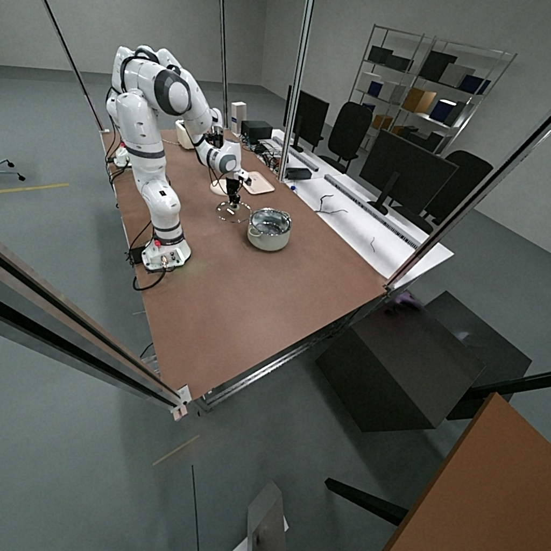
- Is the clear glass pot lid at 232,215 out past 2.3 ft from the camera?
A. Yes
B. No
- A
- Tell me the distance from the viewpoint to the cooking pot at 275,227.
A. 4.2 ft
B. 2.1 ft
- A
- I need to know if the spot at 146,520 is closer than 6 ft to the camera.
A. Yes
B. No
- A
- Length of the straight line joining the clear glass pot lid at 232,215 and the cooking pot at 275,227?
A. 1.8 ft
B. 0.9 ft
- B
- Distance of the spot at 48,391 from the lens?
A. 8.6 ft
B. 18.2 ft
C. 4.0 ft
- C
- Depth comparison between the spot at 248,295 and the spot at 190,199: which is farther?
A. the spot at 248,295
B. the spot at 190,199
- B
- How far off is the spot at 129,471 from the spot at 338,386?
A. 7.3 ft
B. 4.1 ft
- B
- What is the distance between the spot at 146,520 and the spot at 48,391, measured point to point?
A. 3.0 ft
B. 5.7 ft
C. 10.8 ft
D. 20.6 ft
- A
